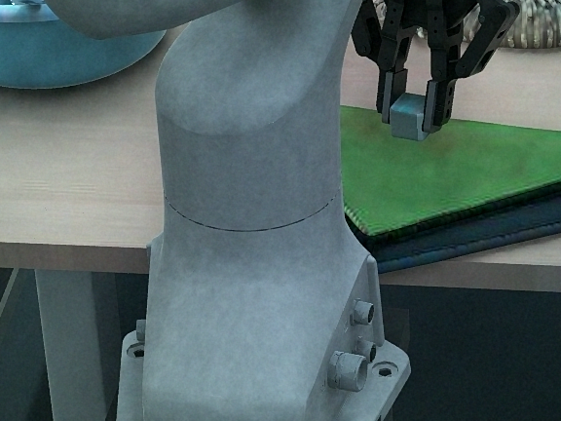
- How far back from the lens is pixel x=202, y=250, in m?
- Roughly 1.66 m from the viewpoint.
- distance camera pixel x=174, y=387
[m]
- 1.64 m, roughly.
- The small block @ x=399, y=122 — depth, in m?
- I'd say 1.92 m.
